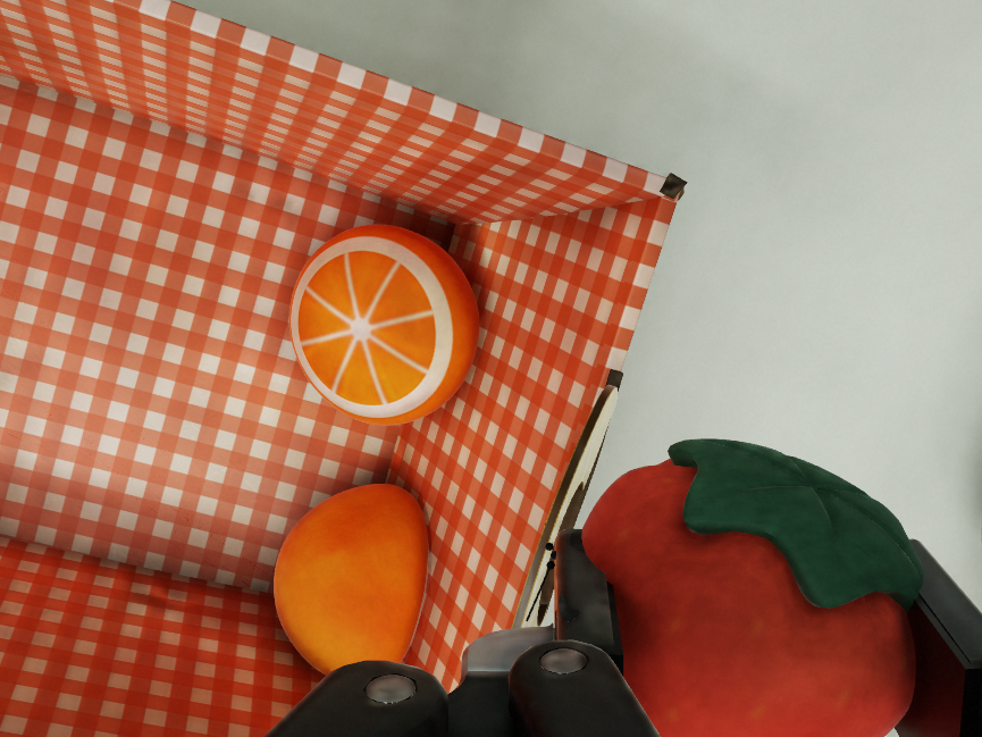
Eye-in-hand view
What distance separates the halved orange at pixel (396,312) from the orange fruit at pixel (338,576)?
0.073 m

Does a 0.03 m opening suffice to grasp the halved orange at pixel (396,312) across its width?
no

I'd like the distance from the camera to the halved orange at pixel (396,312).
0.302 m

